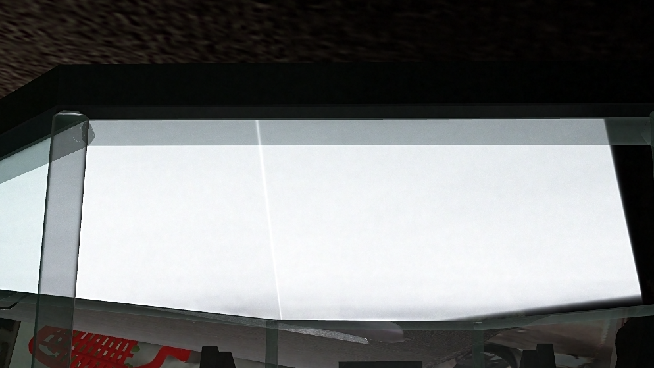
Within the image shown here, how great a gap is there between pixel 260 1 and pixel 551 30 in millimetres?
42

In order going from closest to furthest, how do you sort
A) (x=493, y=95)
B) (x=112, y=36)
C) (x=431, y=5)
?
(x=493, y=95) < (x=431, y=5) < (x=112, y=36)

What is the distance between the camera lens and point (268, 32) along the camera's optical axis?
5.88 inches

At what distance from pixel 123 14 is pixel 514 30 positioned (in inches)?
2.45

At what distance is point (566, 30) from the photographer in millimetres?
130

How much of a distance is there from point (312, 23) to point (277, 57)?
0.061 ft

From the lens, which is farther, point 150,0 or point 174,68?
point 150,0

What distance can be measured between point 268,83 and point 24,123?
0.03 metres

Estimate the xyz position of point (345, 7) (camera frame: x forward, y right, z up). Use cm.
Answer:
(13.5, 0.3, 2.5)

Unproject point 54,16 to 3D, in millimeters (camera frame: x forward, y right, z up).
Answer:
(158, -45, 28)

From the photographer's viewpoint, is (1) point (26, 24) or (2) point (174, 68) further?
(1) point (26, 24)

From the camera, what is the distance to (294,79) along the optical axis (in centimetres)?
7.3

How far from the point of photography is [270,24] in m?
0.15

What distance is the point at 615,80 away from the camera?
0.07 metres

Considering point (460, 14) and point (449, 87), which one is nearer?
point (449, 87)

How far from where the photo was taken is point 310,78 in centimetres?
7.3

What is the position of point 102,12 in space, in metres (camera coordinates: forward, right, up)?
(0.153, -0.036, 0.028)

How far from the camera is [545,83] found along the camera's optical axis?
0.236 feet

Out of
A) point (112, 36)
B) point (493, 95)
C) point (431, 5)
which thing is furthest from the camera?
point (112, 36)

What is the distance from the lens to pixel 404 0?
13.0 cm

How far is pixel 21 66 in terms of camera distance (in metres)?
0.19

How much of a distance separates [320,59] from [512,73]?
87 mm
